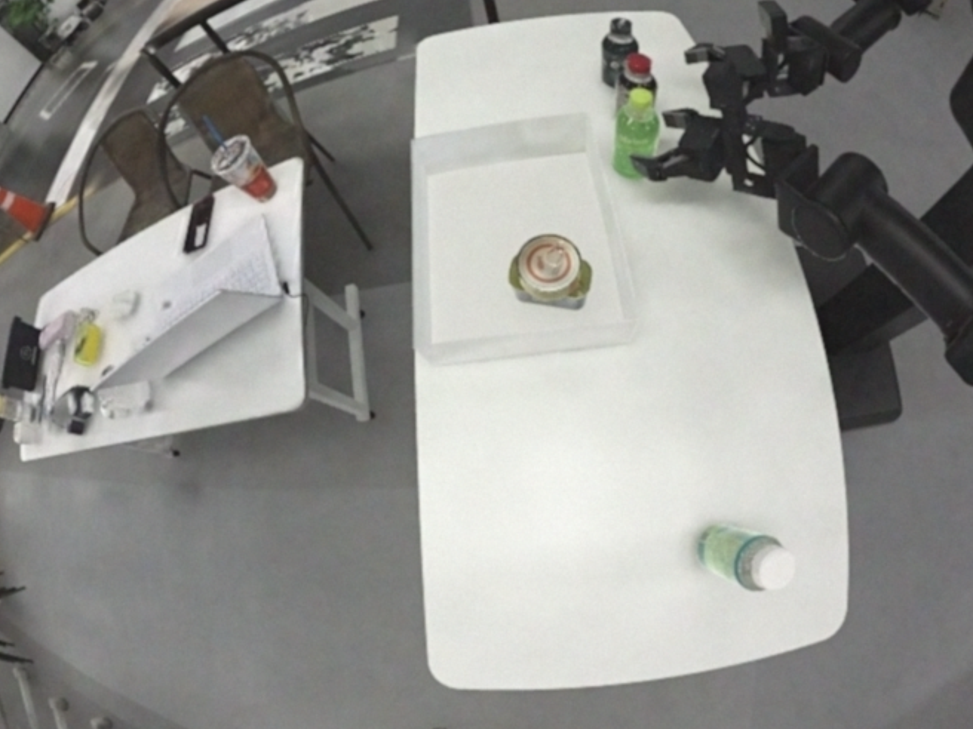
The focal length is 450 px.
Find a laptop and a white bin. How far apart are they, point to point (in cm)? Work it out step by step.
Laptop: at (218, 298), depth ~ 60.7 cm
White bin: at (533, 184), depth ~ 64.0 cm
Offset across the image ~ 50.7 cm
Depth offset = 64.0 - 60.7 = 3.3 cm
Straight-line distance = sqrt(offset across the image**2 + depth offset**2) = sqrt(50.7**2 + 3.3**2) = 50.8 cm
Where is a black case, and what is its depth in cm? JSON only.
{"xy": [20, 335], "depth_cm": 94.5}
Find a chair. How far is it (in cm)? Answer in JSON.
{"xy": [221, 88], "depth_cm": 119.6}
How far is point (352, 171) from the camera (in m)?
1.744
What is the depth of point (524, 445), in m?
0.554
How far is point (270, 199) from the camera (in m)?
0.901
